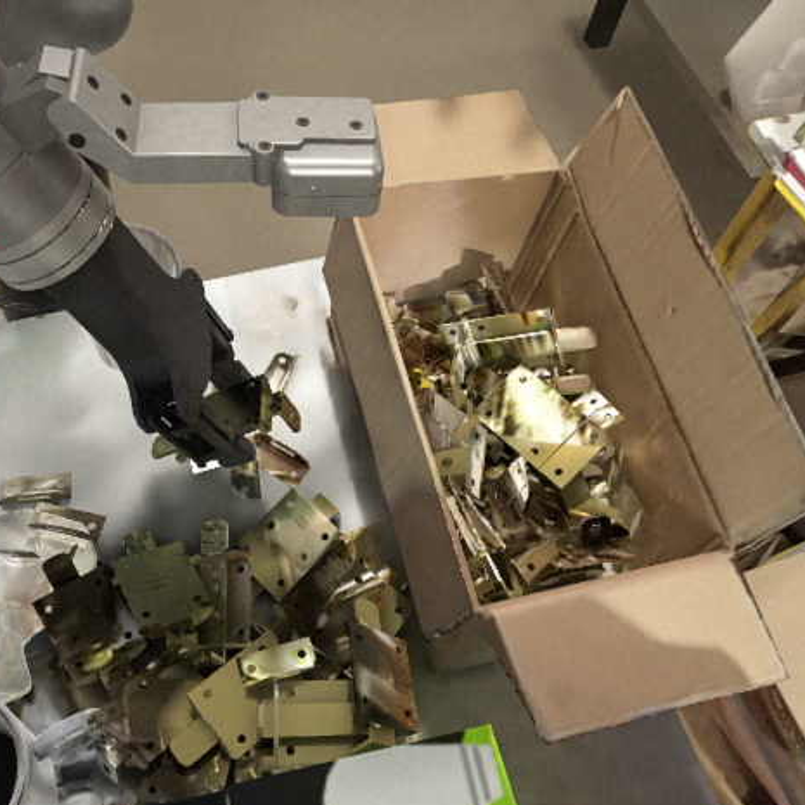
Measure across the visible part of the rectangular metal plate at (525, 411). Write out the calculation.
True size: about 4.0 cm
Edge pixels: (509, 444), (553, 389)
Size in the image = sqrt((553 - 509)^2 + (444 - 389)^2) = 70 px
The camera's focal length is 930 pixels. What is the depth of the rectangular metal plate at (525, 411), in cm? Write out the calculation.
Depth = focal length * true size / size in the image = 930 * 4.0 / 70 = 53.1 cm
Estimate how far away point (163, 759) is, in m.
0.462
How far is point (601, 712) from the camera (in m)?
0.392
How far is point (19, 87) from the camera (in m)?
0.325
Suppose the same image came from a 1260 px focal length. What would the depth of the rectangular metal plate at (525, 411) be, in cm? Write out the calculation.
Depth = focal length * true size / size in the image = 1260 * 4.0 / 70 = 72.0 cm
